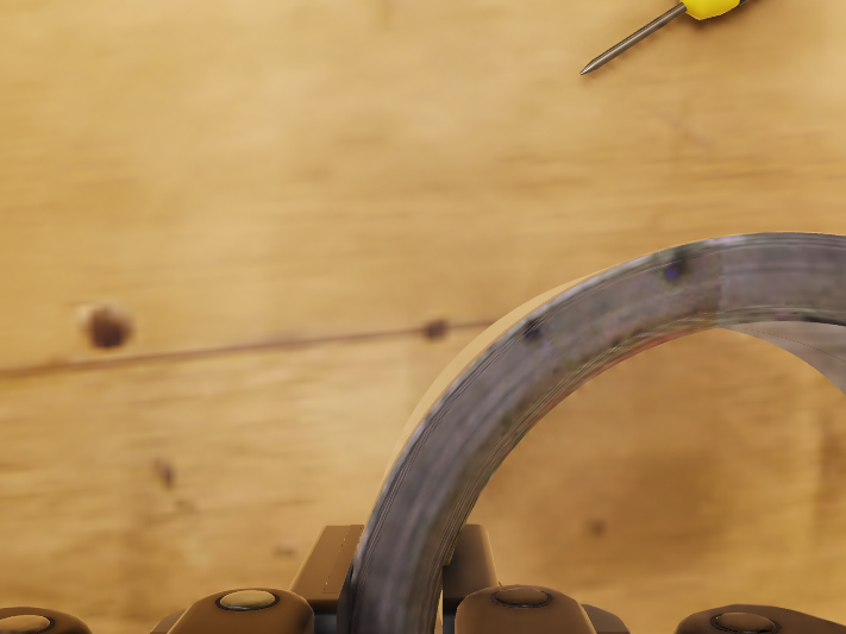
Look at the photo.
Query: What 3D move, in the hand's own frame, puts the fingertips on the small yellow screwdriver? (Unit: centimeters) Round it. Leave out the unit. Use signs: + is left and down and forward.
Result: (-6, -10, 6)
